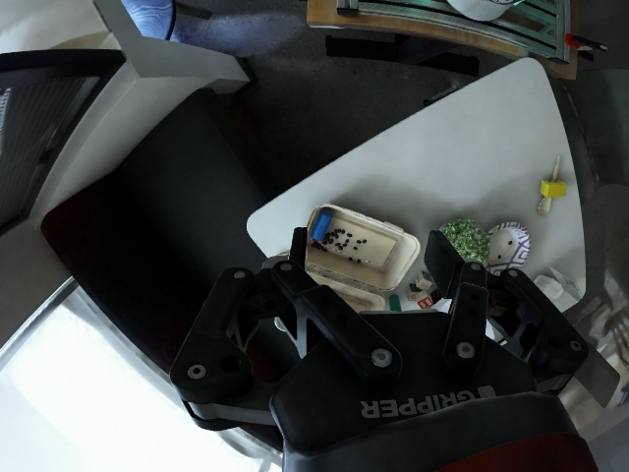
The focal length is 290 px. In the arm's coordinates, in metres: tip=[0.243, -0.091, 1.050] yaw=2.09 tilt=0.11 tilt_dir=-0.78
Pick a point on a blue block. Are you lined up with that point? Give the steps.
Blue block: pixel (319, 236)
Going straight down, the gripper lands at: (351, 109)
Offset right in the picture ≈ -0.059 m
Offset up in the picture ≈ -0.213 m
Picture right, in the arm's axes = (cos(yaw), sin(yaw)) = (cos(2.09), sin(2.09)) = (-0.496, 0.868)
Picture up, in the arm's axes = (-sin(yaw), cos(yaw)) = (-0.868, -0.496)
Move = offset right × picture right + offset up × picture up = -0.059 × (-0.496, 0.868) + (-0.213) × (-0.868, -0.496) = (0.214, 0.054) m
Target = tip + move = (0.243, -0.091) + (0.214, 0.054) = (0.457, -0.037) m
Length of the move = √(0.214² + 0.054²) = 0.221 m
Lined up (within 0.02 m)? 0.221 ≥ 0.02, so no
